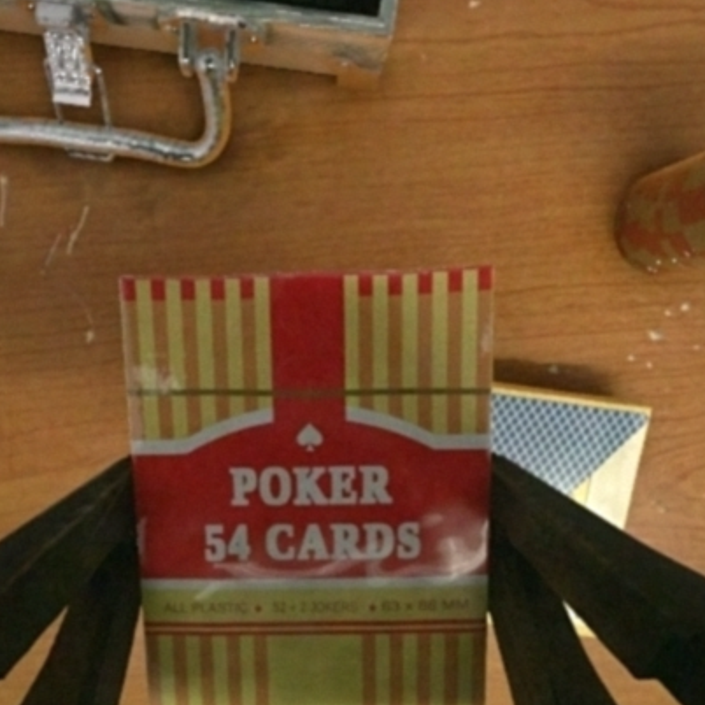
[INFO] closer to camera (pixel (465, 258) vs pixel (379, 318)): Pixel (379, 318)
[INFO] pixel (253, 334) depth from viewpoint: 3.0 inches
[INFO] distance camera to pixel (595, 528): 2.6 inches
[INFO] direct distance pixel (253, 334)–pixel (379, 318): 0.9 inches
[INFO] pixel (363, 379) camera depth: 3.1 inches
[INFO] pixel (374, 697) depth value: 3.3 inches
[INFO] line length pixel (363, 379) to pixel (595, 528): 1.6 inches
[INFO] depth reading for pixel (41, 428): 6.5 inches
